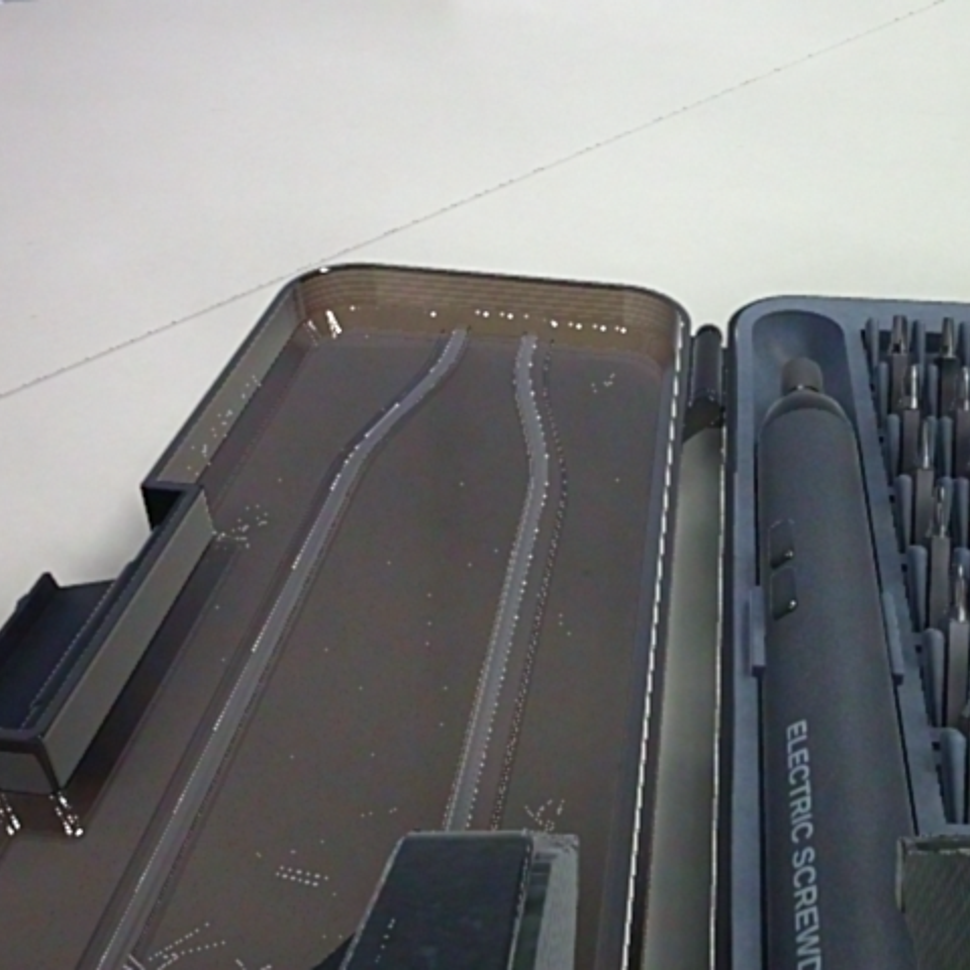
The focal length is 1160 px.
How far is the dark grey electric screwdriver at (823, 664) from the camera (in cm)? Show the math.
Real size: about 1.5 cm
Edges: (765, 665), (889, 663)
Size in pixels = sqrt((889 - 765)^2 + (665 - 663)^2) = 124 px
Depth = focal length * real size / size in pixels = 1160 * 1.5 / 124 = 14.0 cm
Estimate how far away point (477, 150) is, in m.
0.346
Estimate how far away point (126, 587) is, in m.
0.154
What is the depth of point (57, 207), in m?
0.306
